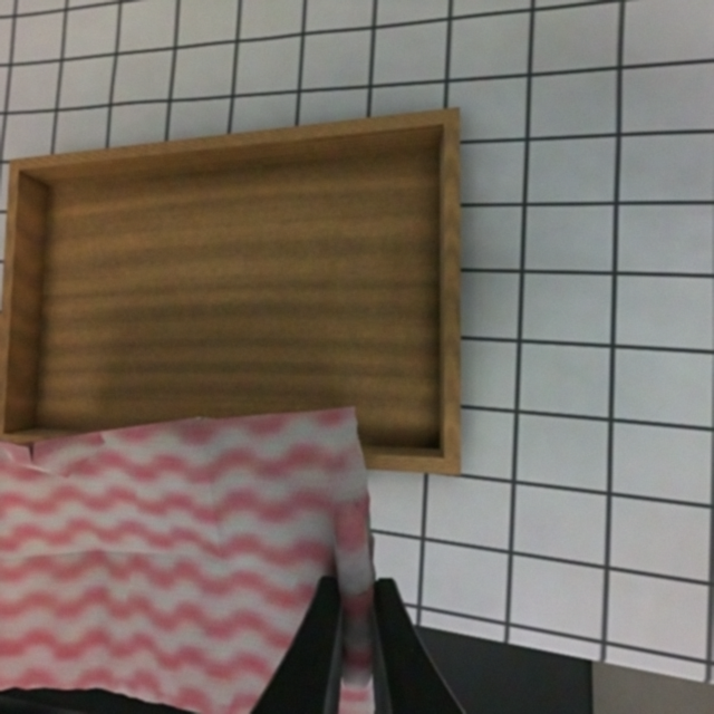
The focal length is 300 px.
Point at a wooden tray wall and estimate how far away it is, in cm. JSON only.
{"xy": [22, 346], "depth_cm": 20.0}
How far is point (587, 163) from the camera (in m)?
0.168
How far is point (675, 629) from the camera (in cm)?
15.3
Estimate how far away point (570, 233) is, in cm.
16.8
